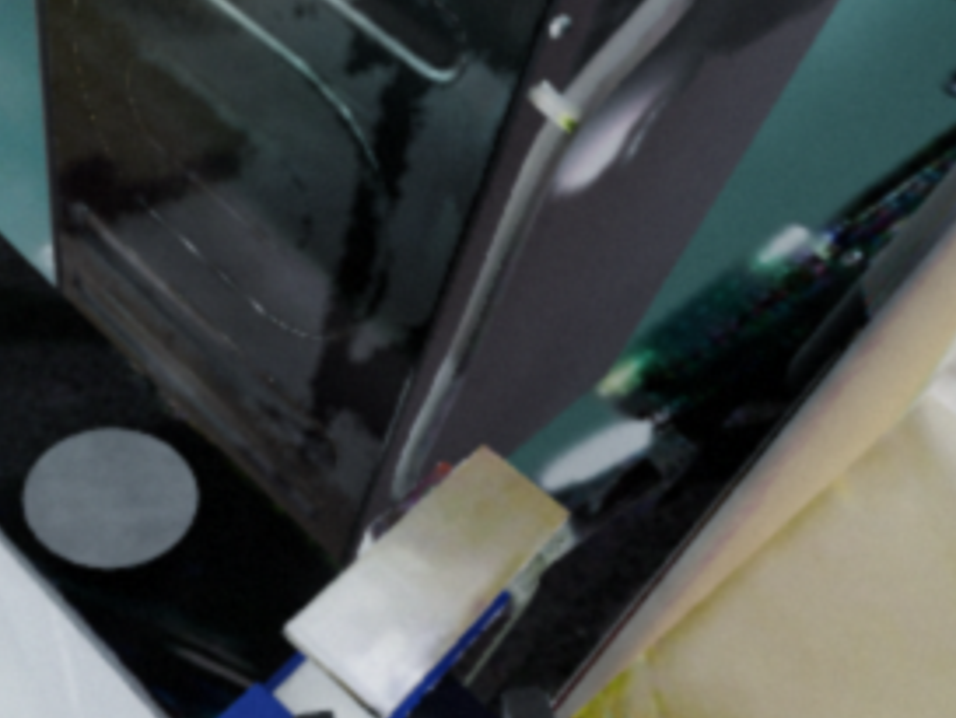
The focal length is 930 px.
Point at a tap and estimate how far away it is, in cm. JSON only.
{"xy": [453, 565], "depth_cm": 28.4}
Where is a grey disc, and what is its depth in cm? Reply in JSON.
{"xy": [106, 523], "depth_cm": 41.4}
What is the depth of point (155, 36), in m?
0.735
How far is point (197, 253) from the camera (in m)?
0.858
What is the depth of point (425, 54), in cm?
57.7
